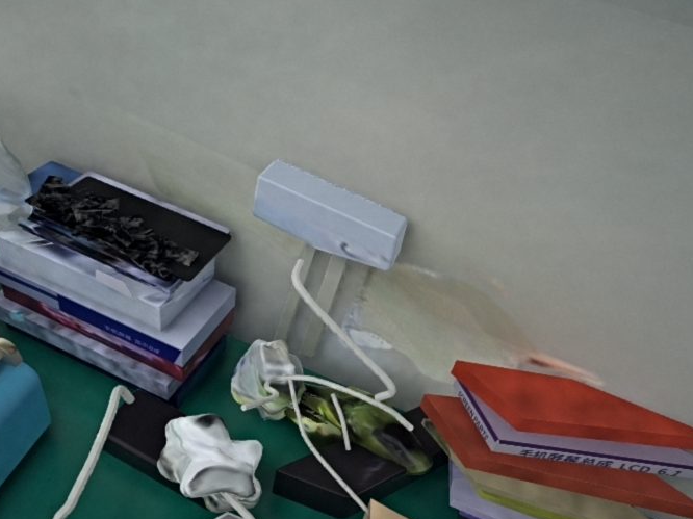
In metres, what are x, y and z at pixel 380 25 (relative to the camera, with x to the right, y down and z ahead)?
(0.023, -0.158, 0.410)

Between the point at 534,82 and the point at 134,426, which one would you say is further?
the point at 134,426

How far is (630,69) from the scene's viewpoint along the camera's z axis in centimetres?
36.8

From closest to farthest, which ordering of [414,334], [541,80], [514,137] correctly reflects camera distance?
1. [541,80]
2. [514,137]
3. [414,334]

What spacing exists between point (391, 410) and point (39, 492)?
0.978 ft

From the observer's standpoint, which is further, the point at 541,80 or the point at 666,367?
the point at 666,367

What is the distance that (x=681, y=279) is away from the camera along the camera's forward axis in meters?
0.432

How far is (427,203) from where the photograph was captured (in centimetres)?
47.5

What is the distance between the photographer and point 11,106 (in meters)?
0.587

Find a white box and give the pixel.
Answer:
(69, 267)

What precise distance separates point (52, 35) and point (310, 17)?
0.805 feet

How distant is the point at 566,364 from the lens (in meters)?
0.514

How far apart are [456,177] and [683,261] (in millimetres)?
169

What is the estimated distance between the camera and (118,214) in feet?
1.790

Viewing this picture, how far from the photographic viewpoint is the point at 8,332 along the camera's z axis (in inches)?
24.25

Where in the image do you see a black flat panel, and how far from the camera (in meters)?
(149,234), 0.527 meters

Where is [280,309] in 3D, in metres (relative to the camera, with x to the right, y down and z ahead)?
(-0.066, 0.050, 0.609)

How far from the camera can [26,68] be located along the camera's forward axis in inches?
21.72

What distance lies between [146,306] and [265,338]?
0.158 m
